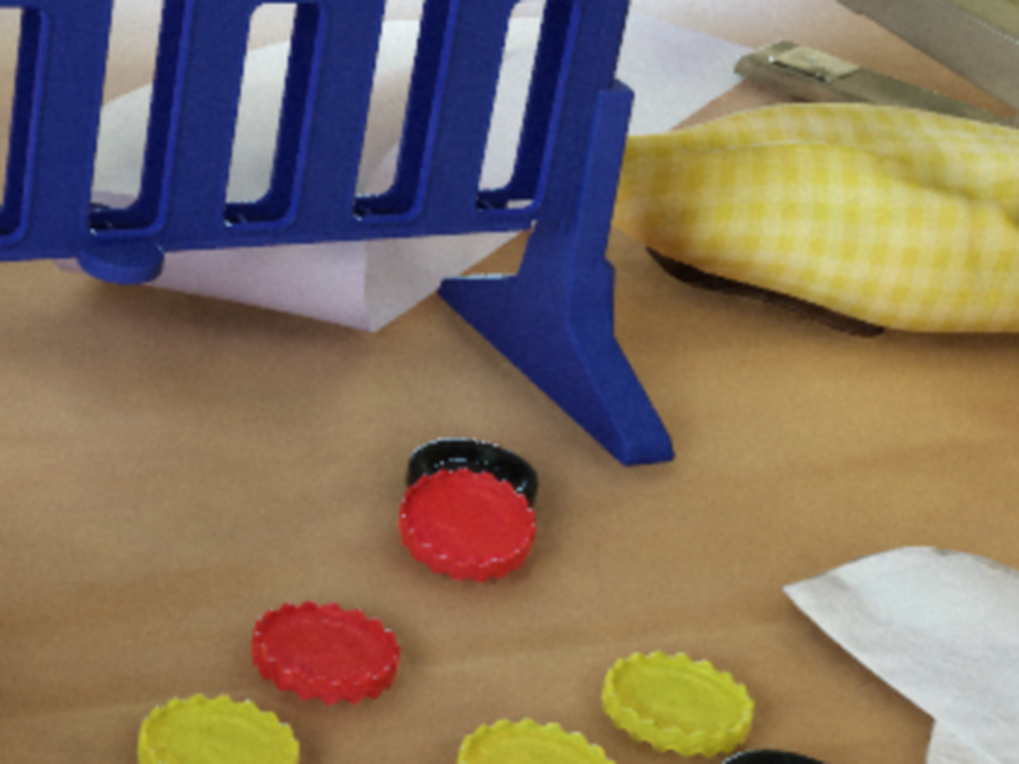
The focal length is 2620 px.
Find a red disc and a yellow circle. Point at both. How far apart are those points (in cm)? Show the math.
Red disc: pixel (353, 671), depth ≈ 54.7 cm
Yellow circle: pixel (215, 750), depth ≈ 51.4 cm
Gap across the image ≈ 3.1 cm
Depth gap = 54.7 − 51.4 = 3.3 cm
Total distance = √(gap across the image² + depth gap²) = √(3.1² + 3.3²) = 4.5 cm
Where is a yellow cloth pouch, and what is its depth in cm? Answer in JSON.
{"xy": [958, 236], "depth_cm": 73.6}
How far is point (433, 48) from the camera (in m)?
0.642
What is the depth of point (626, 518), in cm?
63.2
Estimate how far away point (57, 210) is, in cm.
60.4
